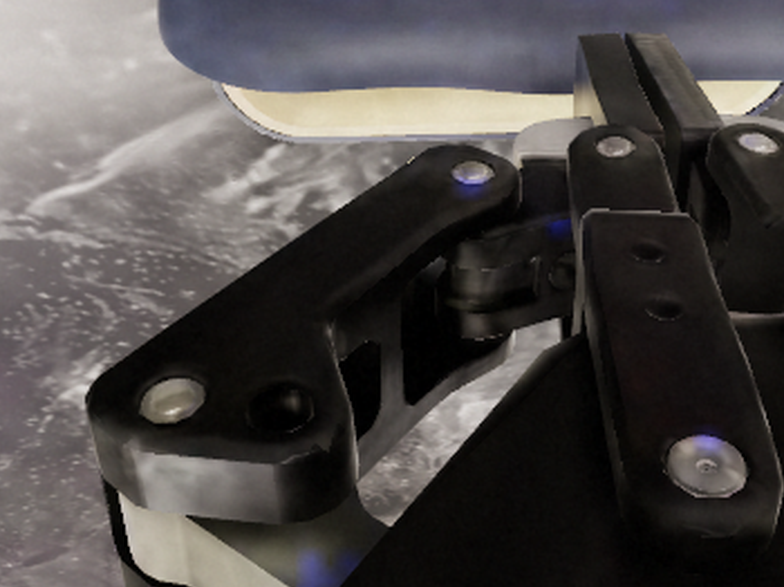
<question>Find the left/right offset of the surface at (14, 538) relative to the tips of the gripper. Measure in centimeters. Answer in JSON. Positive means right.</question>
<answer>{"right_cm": -21}</answer>
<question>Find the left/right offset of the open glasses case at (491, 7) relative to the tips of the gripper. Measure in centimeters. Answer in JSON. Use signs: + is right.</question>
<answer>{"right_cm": -2}</answer>
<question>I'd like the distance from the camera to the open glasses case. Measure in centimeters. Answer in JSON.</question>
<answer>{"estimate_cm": 19}</answer>
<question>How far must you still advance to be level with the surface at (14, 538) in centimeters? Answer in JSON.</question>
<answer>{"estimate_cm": 16}</answer>
